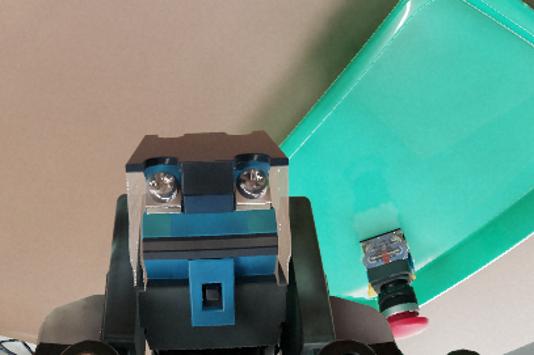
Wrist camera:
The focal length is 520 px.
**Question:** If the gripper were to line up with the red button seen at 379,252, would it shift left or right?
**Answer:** right

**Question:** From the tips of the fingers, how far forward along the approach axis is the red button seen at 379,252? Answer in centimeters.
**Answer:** 14.8

